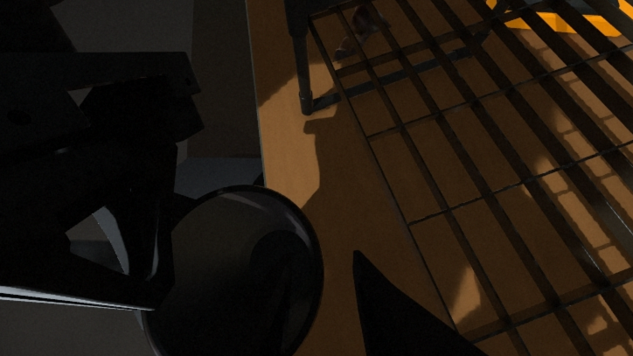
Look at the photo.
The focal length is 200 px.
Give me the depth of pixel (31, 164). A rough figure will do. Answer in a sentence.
Pixel (31, 164) sits about 5 cm away.
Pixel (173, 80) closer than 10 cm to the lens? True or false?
true
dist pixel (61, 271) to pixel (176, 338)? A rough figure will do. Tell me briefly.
Roughly 7 cm in a straight line.
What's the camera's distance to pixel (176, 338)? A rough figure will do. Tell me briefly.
10 cm or so.
